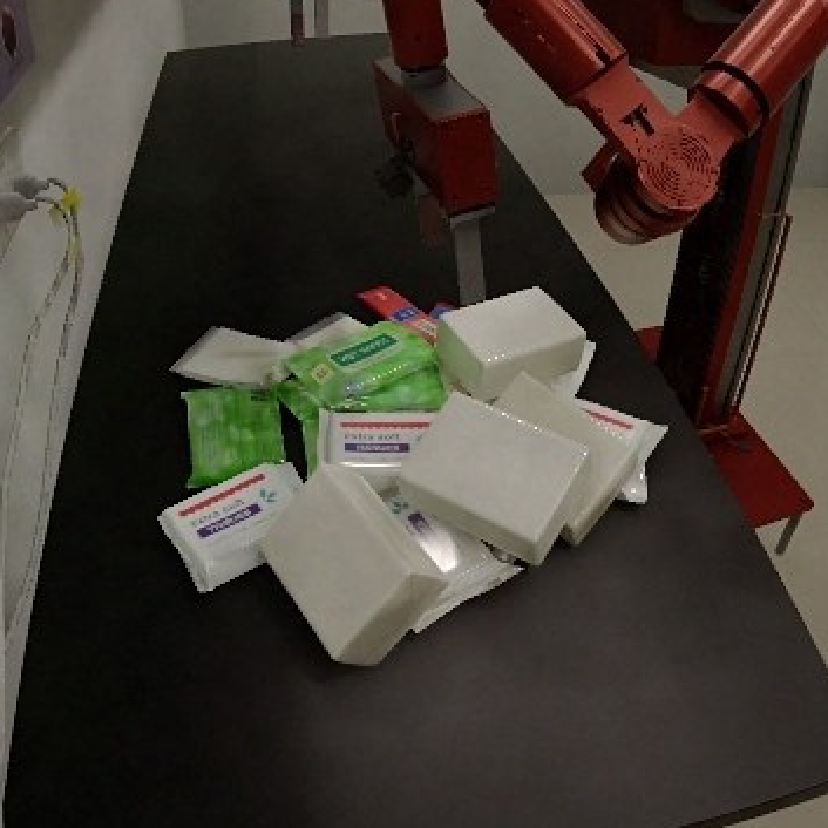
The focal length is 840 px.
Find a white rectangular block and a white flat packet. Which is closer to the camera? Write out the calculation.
White rectangular block: pixel (322, 561), depth: about 57.1 cm
White flat packet: pixel (221, 355), depth: about 84.6 cm
Compare the depths: 57.1 < 84.6
Closer to the camera: white rectangular block
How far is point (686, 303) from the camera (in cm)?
136.1
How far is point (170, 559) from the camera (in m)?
0.655
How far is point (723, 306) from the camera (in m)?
1.223
